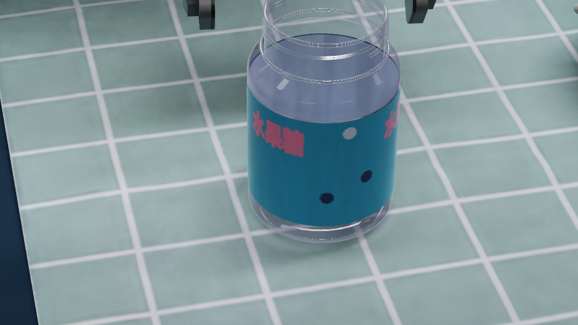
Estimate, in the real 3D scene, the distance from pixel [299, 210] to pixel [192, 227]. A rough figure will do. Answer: 5 cm
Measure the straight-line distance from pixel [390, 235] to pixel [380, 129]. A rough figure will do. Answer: 6 cm
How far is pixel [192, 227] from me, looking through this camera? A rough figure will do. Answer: 68 cm
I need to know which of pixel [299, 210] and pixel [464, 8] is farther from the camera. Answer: pixel [464, 8]
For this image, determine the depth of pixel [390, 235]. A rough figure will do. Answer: 68 cm
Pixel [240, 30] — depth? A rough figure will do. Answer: 80 cm
